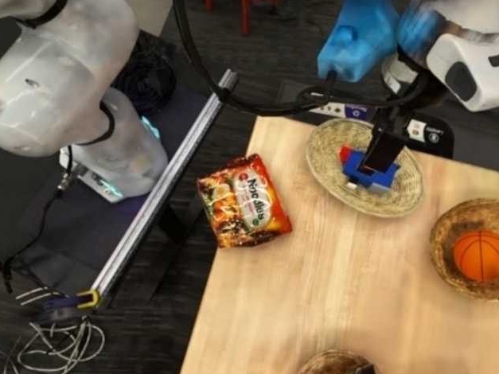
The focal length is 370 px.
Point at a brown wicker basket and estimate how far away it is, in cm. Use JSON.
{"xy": [438, 232], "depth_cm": 63.3}
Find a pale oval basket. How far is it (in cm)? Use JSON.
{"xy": [312, 161], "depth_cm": 68.7}
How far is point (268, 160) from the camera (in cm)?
72.6
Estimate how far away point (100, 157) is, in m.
0.628
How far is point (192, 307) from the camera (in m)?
1.584
